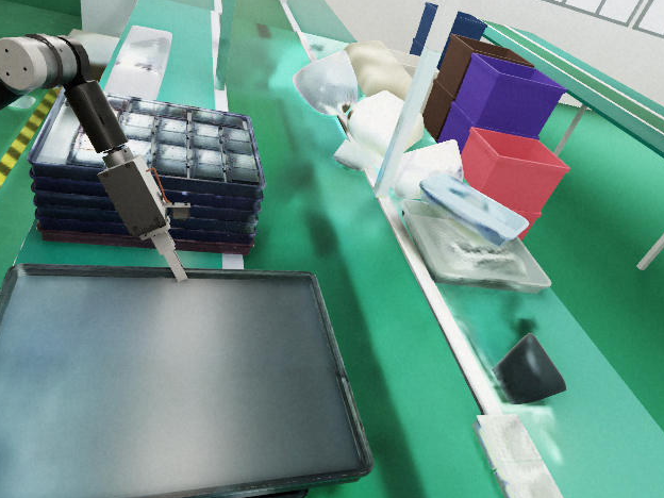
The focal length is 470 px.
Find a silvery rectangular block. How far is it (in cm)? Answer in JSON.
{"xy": [198, 133], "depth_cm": 102.3}
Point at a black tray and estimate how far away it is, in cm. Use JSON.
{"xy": [138, 344], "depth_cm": 57.3}
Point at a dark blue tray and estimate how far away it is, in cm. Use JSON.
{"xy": [54, 200], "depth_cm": 84.6}
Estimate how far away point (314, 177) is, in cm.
140.1
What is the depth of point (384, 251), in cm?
119.3
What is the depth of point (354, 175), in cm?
148.4
